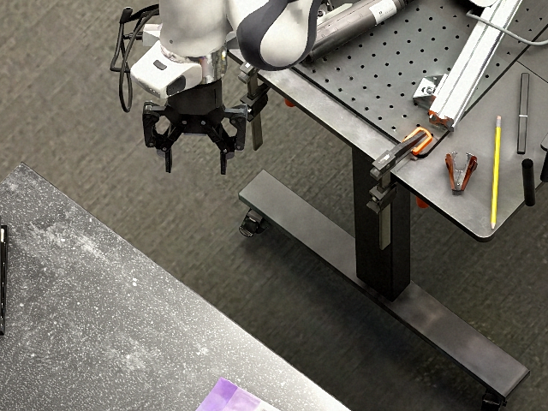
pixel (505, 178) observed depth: 380 cm
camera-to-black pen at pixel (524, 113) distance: 384 cm
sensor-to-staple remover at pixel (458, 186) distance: 378 cm
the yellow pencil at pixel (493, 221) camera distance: 376 cm
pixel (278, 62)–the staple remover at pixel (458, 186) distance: 53 cm
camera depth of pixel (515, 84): 387 cm
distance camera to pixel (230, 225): 465 cm
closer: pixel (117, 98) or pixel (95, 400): pixel (95, 400)
